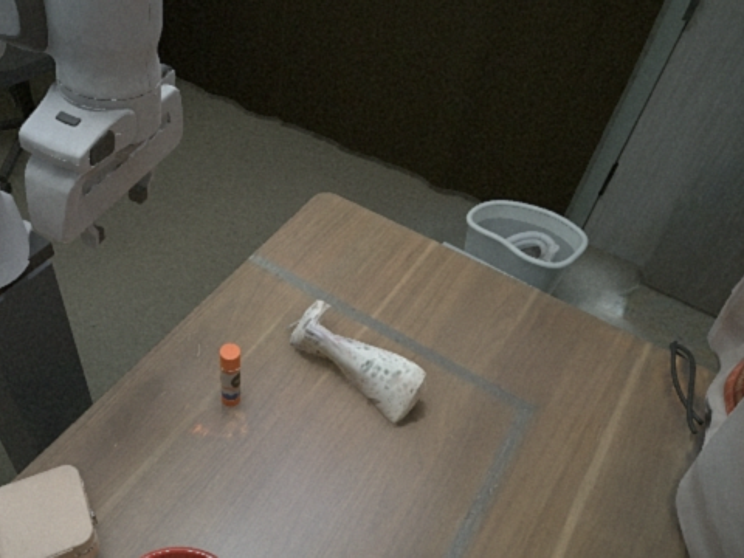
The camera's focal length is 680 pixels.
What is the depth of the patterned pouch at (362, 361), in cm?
89.7
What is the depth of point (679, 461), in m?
0.856
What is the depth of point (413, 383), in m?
0.855
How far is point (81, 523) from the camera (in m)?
0.725
